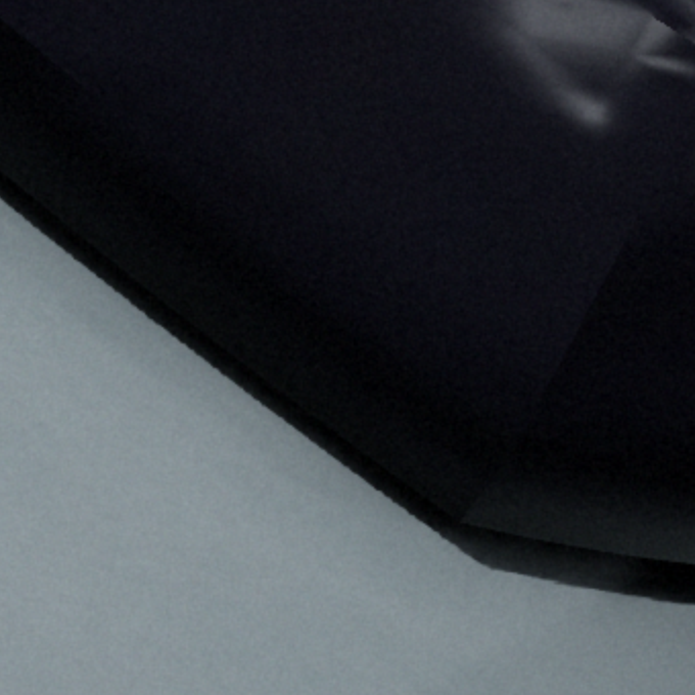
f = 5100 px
(1) If I'm looking through this camera, how far away is pixel (281, 432)? Use cm.
Solution: 152 cm
(2) Distance of pixel (597, 642) from the lens? Use cm.
Solution: 151 cm
(3) Need depth of the dark bag at (659, 344) from the camera. Use cm.
Solution: 152 cm
(4) Check: pixel (201, 82) nearer than 80 cm to camera?
Solution: No
